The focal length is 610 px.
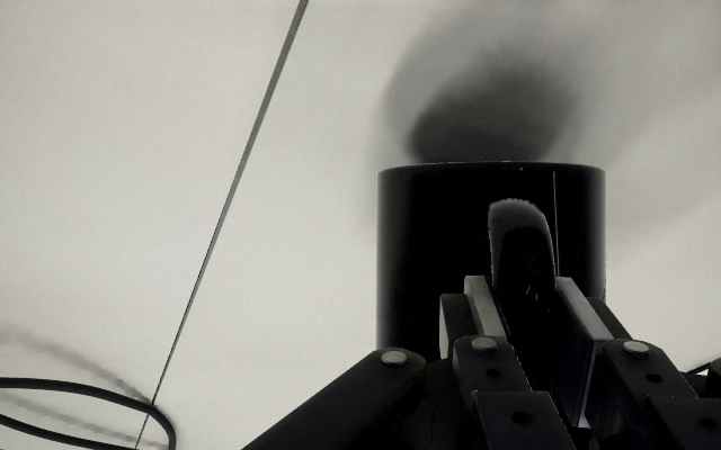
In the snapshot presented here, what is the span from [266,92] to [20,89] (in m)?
0.10

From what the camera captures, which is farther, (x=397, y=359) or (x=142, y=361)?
(x=142, y=361)

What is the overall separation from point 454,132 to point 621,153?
0.227 feet

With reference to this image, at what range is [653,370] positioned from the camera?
11.4 cm

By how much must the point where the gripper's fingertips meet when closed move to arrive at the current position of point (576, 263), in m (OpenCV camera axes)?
(0.026, -0.010, 0.025)

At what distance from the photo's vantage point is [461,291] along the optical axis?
0.19 meters

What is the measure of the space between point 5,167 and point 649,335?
0.35m

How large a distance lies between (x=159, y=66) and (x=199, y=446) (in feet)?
1.35

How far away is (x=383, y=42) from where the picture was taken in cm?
21.7

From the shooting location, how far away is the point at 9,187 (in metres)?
0.29

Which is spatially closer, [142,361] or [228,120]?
[228,120]

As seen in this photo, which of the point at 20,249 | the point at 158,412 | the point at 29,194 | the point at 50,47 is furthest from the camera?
the point at 158,412

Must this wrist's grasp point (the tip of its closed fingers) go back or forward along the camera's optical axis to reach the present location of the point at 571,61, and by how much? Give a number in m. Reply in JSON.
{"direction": "forward", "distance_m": 0.051}

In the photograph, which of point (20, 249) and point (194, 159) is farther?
point (20, 249)

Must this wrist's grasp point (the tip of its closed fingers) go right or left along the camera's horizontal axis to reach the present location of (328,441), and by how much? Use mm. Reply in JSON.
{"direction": "left", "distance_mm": 46}

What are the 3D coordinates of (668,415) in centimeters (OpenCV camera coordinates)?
(4.7, 2.9, 9.3)

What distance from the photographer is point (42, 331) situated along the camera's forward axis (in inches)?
15.67

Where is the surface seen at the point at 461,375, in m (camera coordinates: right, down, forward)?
(0.019, 0.028, 0.113)

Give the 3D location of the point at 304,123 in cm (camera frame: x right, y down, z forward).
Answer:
(-2.3, -4.1, 24.8)

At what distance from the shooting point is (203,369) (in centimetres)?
42.8

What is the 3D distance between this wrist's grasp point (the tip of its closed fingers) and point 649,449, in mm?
72

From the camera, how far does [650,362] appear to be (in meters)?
0.12

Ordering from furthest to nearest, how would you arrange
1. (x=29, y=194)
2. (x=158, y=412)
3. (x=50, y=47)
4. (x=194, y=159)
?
(x=158, y=412) → (x=29, y=194) → (x=194, y=159) → (x=50, y=47)

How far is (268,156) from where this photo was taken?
26.4 centimetres

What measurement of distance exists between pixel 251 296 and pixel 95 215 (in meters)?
0.10

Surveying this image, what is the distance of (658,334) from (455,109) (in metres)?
0.21

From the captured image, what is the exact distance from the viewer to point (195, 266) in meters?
0.33
